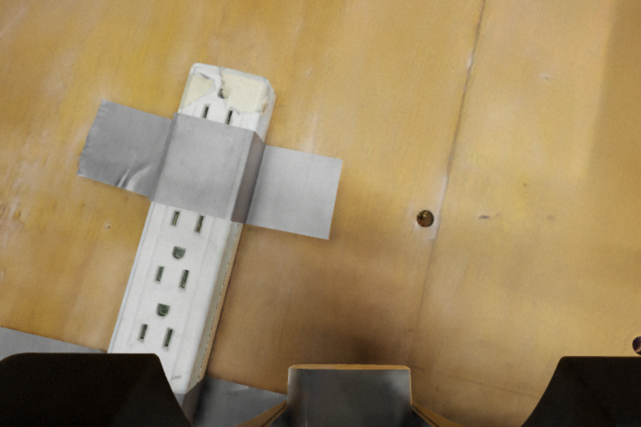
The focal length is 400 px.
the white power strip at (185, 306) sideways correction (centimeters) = left: 7.8
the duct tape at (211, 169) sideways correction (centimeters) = left: 6.8
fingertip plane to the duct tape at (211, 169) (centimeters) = 8.5
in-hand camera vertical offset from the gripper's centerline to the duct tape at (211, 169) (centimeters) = up: 6.5
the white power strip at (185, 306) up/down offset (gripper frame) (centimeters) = up: 0.5
